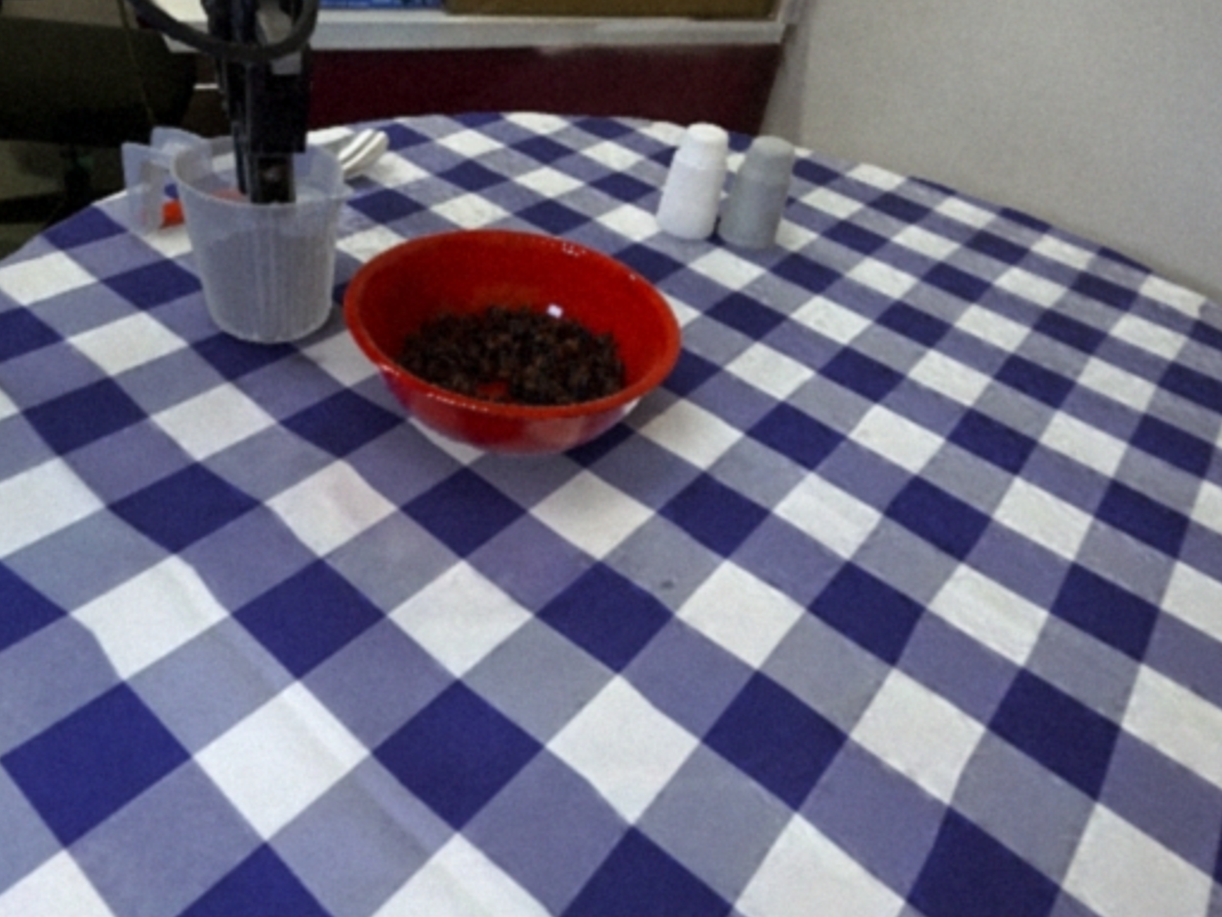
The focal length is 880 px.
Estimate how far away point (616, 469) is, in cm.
43.3
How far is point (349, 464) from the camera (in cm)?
41.0
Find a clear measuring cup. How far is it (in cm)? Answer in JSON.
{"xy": [282, 282], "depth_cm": 44.4}
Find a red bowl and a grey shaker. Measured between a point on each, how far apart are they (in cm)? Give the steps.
Red bowl: pixel (478, 273), depth ≈ 49.0 cm
Grey shaker: pixel (748, 230), depth ≈ 62.5 cm
Difference across the image ≈ 19.1 cm
Depth difference = 62.5 − 49.0 = 13.5 cm
Distance = √(difference across the image² + depth difference²) = √(19.1² + 13.5²) = 23.4 cm
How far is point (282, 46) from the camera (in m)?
0.280
